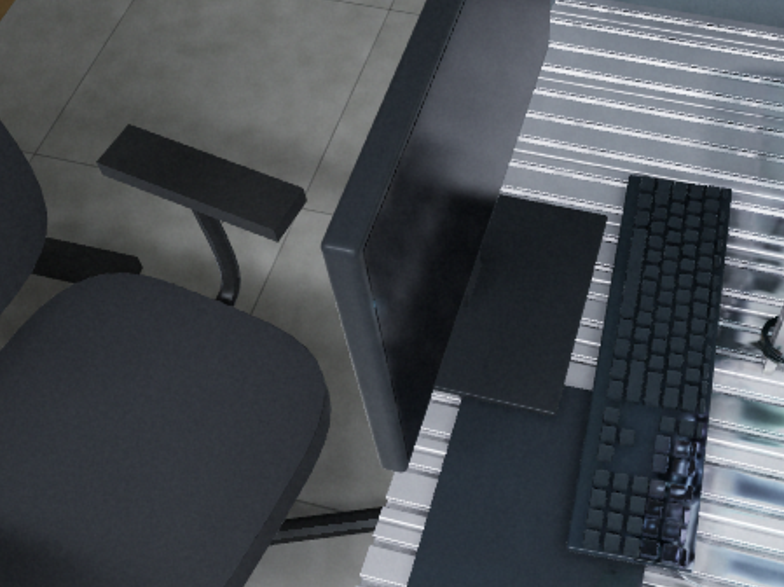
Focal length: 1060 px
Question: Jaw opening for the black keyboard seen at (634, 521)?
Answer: Approx. 116 mm.

